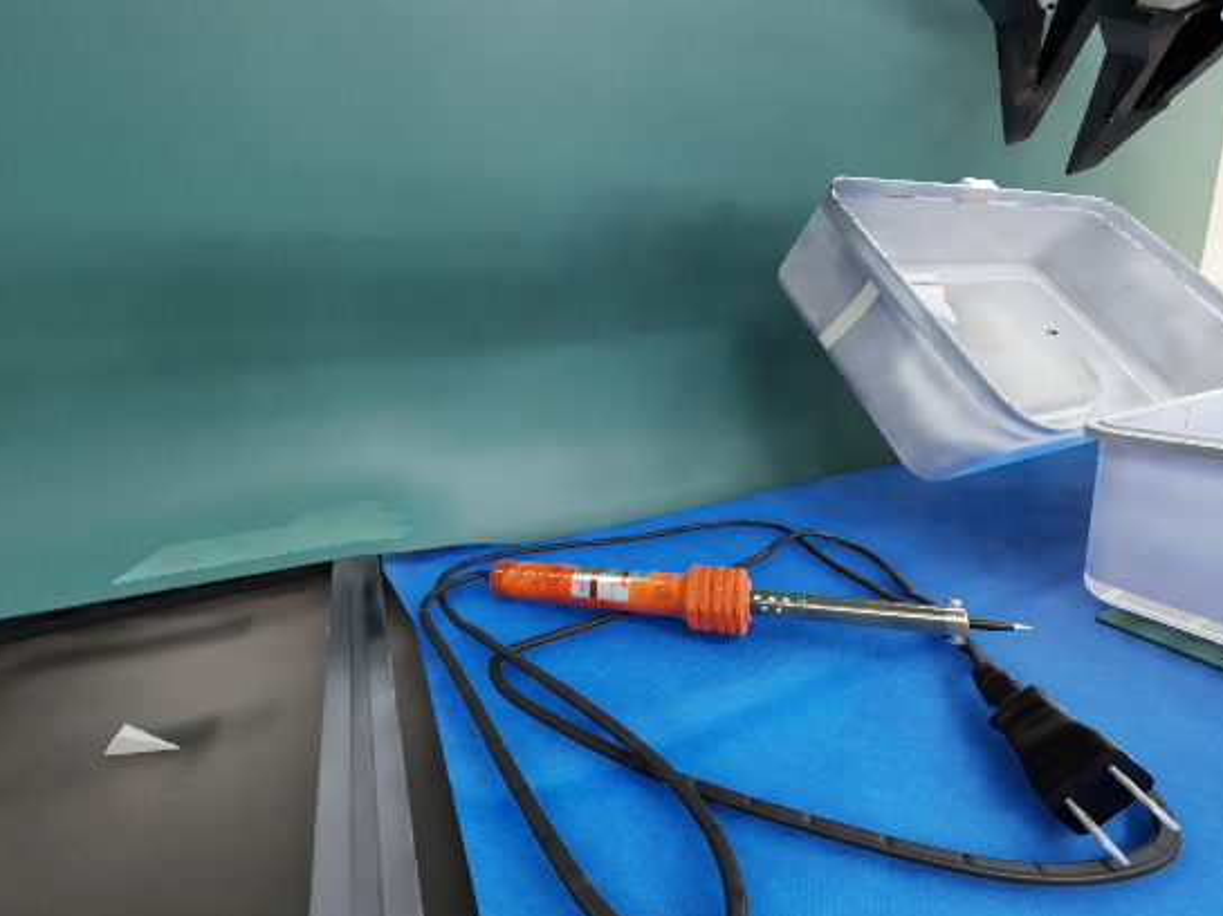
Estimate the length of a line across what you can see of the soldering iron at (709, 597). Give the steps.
Actual size ≈ 19.5 cm
Opposite edges: (489, 573), (1003, 630)
Size in pixels = sqrt((1003 - 489)^2 + (630 - 573)^2) = 517 px
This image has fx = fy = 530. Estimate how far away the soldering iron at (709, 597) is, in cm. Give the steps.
Distance from the camera = focal length * actual size / size in pixels = 530 * 19.5 / 517 = 20.0 cm
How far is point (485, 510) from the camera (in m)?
0.308
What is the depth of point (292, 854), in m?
0.136
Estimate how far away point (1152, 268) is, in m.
0.410
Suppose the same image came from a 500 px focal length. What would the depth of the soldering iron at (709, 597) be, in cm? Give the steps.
Distance from the camera = focal length * actual size / size in pixels = 500 * 19.5 / 517 = 18.9 cm
